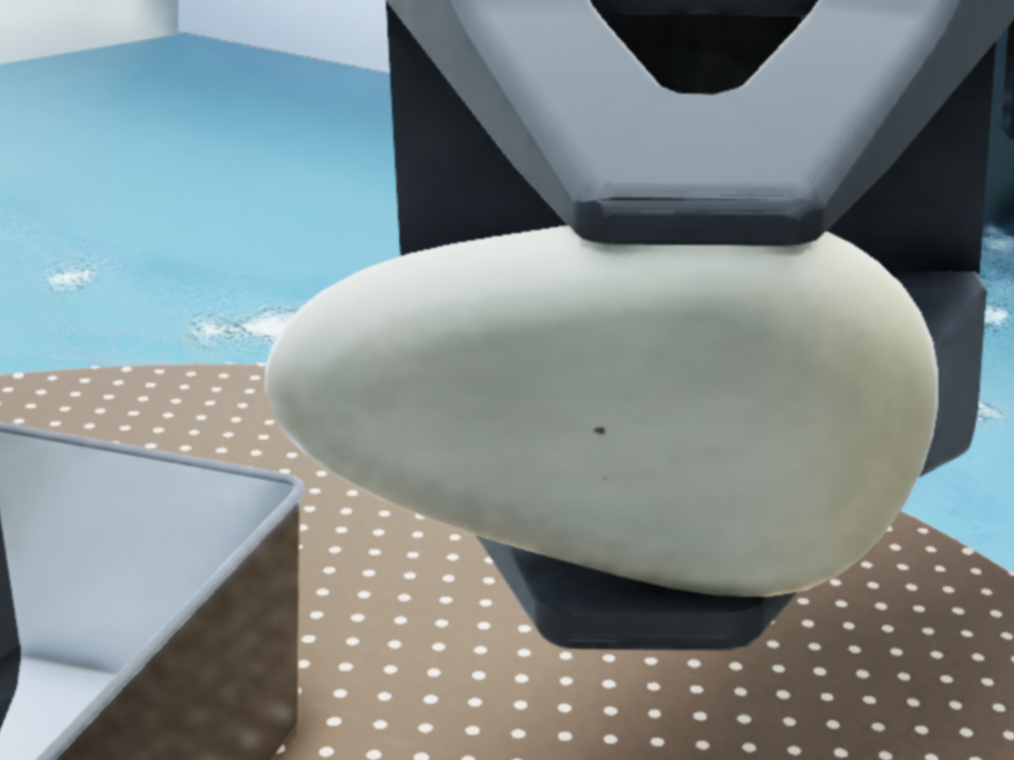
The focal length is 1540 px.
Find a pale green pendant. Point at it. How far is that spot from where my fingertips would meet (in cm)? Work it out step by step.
Where the fingertips would meet: pixel (543, 535), depth ≈ 8.5 cm
Pale green pendant: pixel (472, 356), depth ≈ 9.5 cm
Forward = object depth − fingertip depth = 9.5 − 8.5 = 1.0 cm
Right of the fingertips ≈ -0.5 cm
Down from the fingertips ≈ -0.9 cm
Distance = √(forward² + right² + down²) = √(1.0² + (-0.5)² + (-0.9)²) = 1.4 cm
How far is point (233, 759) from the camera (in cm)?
36.2
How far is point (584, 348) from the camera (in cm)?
9.4
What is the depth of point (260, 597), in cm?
36.4
